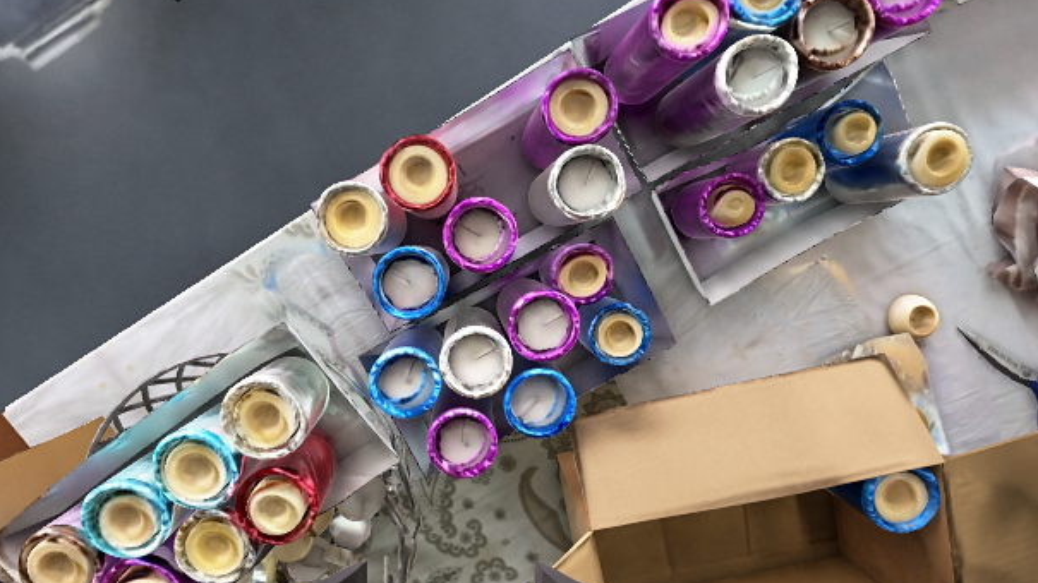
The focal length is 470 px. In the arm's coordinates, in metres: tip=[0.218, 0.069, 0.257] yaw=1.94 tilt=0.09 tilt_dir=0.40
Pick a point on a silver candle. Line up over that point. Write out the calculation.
Silver candle: at (601, 177)
Spot straight below the gripper: (456, 413)
Error right in the image ≈ 0.101 m
Error up in the image ≈ 0.166 m
Image right, in the arm's axes = (cos(yaw), sin(yaw)) = (cos(1.94), sin(1.94)) = (-0.361, 0.933)
Image up, in the arm's axes = (-sin(yaw), cos(yaw)) = (-0.933, -0.361)
Move = error right × image right + error up × image up = 0.101 × (-0.361, 0.933) + 0.166 × (-0.933, -0.361) = (-0.191, 0.034) m
Target = tip + move = (0.218, 0.069) + (-0.191, 0.034) = (0.027, 0.103) m
Length of the move = √((-0.191)² + 0.034²) = 0.194 m
Already lined up (within 0.02 m)? 0.194 ≥ 0.02, so no
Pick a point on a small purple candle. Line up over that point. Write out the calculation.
Small purple candle: at (712, 203)
Spot straight below the gripper: (456, 413)
Error right in the image ≈ 0.203 m
Error up in the image ≈ 0.152 m
Image right, in the arm's axes = (cos(yaw), sin(yaw)) = (cos(1.94), sin(1.94)) = (-0.361, 0.933)
Image up, in the arm's axes = (-sin(yaw), cos(yaw)) = (-0.933, -0.361)
Move = error right × image right + error up × image up = 0.203 × (-0.361, 0.933) + 0.152 × (-0.933, -0.361) = (-0.215, 0.135) m
Target = tip + move = (0.218, 0.069) + (-0.215, 0.135) = (0.003, 0.204) m
Length of the move = √((-0.215)² + 0.135²) = 0.254 m
Already lined up (within 0.02 m)? 0.254 ≥ 0.02, so no
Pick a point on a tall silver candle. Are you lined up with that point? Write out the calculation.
Tall silver candle: at (754, 74)
Spot straight below the gripper: (456, 413)
Error right in the image ≈ 0.201 m
Error up in the image ≈ 0.234 m
Image right, in the arm's axes = (cos(yaw), sin(yaw)) = (cos(1.94), sin(1.94)) = (-0.361, 0.933)
Image up, in the arm's axes = (-sin(yaw), cos(yaw)) = (-0.933, -0.361)
Move = error right × image right + error up × image up = 0.201 × (-0.361, 0.933) + 0.234 × (-0.933, -0.361) = (-0.291, 0.103) m
Target = tip + move = (0.218, 0.069) + (-0.291, 0.103) = (-0.073, 0.172) m
Length of the move = √((-0.291)² + 0.103²) = 0.309 m
Lined up (within 0.02 m)? 0.309 ≥ 0.02, so no
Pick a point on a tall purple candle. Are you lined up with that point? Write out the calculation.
Tall purple candle: at (661, 59)
Spot straight below the gripper: (456, 413)
Error right in the image ≈ 0.140 m
Error up in the image ≈ 0.246 m
Image right, in the arm's axes = (cos(yaw), sin(yaw)) = (cos(1.94), sin(1.94)) = (-0.361, 0.933)
Image up, in the arm's axes = (-sin(yaw), cos(yaw)) = (-0.933, -0.361)
Move = error right × image right + error up × image up = 0.140 × (-0.361, 0.933) + 0.246 × (-0.933, -0.361) = (-0.280, 0.042) m
Target = tip + move = (0.218, 0.069) + (-0.280, 0.042) = (-0.062, 0.111) m
Length of the move = √((-0.280)² + 0.042²) = 0.283 m
Lined up (within 0.02 m)? 0.283 ≥ 0.02, so no
